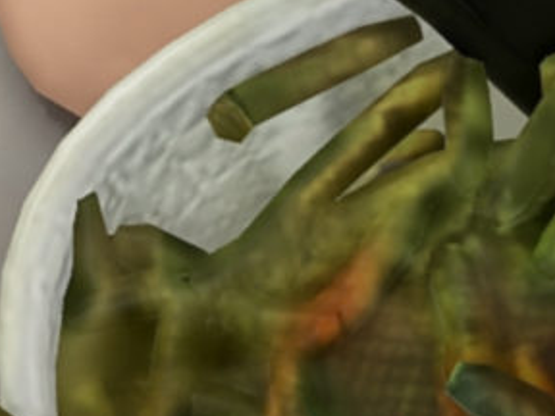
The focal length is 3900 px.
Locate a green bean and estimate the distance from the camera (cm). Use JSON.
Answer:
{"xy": [542, 411], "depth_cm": 36.0}

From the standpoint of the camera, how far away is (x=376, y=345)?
0.379 metres

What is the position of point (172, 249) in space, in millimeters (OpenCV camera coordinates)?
(-10, 4, 385)

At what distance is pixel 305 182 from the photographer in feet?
1.266

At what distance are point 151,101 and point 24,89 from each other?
0.095m

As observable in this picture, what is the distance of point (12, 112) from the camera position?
0.477 m

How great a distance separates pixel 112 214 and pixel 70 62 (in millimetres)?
82

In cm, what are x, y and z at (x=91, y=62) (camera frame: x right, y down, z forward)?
(-2.2, -1.7, 46.7)

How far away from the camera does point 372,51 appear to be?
39.1 centimetres

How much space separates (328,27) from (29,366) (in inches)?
1.82

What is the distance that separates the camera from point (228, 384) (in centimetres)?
38.2

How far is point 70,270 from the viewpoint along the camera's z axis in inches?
15.12

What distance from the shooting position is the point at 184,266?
38.4 centimetres

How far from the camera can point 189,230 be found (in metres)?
0.399
